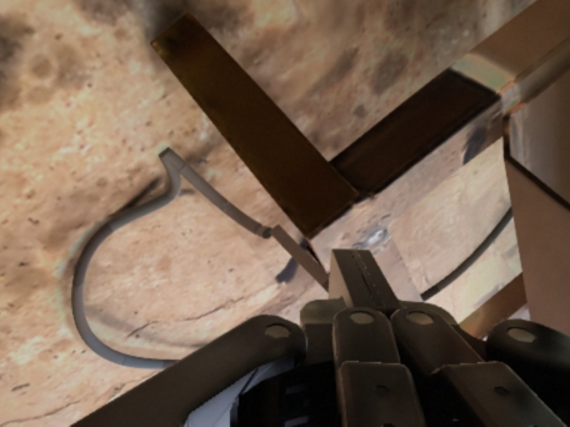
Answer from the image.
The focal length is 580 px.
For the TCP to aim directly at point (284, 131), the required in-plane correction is 1.0 centimeters to the left and 2.0 centimeters up.
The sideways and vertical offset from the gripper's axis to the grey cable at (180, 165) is 7.1 centimeters to the left and 2.6 centimeters down.
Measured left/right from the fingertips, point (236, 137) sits 3.3 centimeters to the left.
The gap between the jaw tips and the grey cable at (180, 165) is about 23.6 centimeters.
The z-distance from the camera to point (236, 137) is 28.1 centimeters.
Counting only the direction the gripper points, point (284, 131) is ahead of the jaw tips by 11.5 centimeters.
